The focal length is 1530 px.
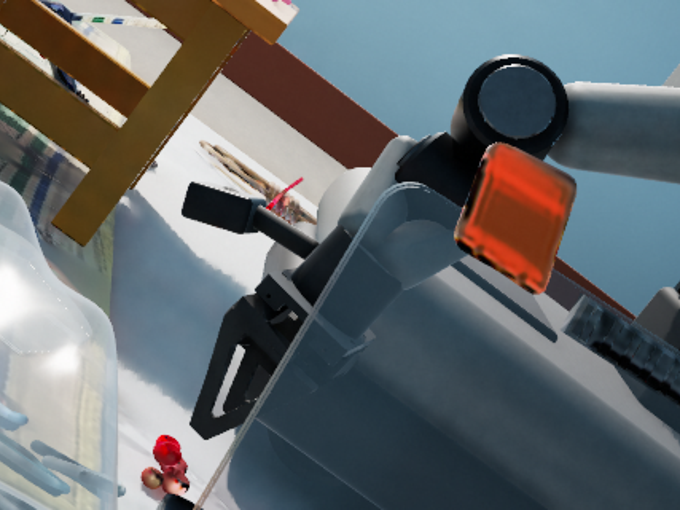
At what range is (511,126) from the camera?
0.90 m

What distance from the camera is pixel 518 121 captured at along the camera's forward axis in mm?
896

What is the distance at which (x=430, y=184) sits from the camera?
91.4cm

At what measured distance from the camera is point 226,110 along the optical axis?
8.818 ft

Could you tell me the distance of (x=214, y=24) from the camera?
1.26 meters

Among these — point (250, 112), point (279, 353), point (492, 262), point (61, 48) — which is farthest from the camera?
point (250, 112)

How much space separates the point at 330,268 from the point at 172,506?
0.17 metres

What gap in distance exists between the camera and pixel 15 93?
1279 millimetres

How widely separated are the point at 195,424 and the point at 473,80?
263mm

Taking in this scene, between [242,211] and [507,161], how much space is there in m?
0.34

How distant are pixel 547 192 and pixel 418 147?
1.085 feet

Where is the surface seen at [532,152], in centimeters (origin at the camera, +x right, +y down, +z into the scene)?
(11.4, -6.1, 89.9)

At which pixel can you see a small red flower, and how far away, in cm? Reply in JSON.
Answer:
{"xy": [150, 478], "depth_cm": 93.1}

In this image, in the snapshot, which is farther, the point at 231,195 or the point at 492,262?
the point at 231,195

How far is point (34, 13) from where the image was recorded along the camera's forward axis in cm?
158.8

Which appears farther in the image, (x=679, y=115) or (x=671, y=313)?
(x=671, y=313)

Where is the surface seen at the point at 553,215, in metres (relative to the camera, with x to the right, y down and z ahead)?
(0.084, -0.015, 0.600)

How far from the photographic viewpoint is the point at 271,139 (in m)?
2.76
